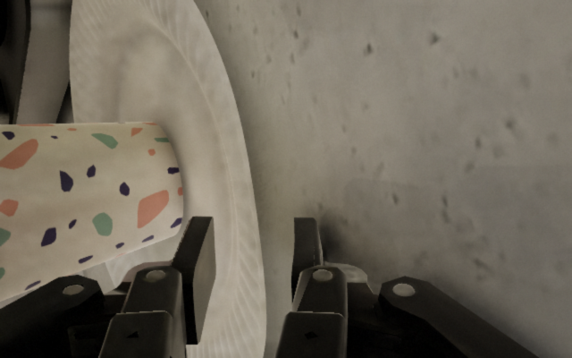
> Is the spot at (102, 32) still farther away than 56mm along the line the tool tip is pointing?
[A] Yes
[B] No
A
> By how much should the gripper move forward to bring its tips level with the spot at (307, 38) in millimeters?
5mm
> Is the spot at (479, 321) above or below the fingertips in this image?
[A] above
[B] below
B
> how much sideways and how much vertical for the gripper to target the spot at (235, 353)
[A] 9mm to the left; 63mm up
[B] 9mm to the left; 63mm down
B
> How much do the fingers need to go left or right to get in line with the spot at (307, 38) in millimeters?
18mm to the right
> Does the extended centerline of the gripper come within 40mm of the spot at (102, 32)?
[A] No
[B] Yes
A
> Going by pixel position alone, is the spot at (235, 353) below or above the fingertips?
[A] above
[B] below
B
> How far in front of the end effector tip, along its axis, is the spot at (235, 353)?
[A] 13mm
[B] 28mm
B
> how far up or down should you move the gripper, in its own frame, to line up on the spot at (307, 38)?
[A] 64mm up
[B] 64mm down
A
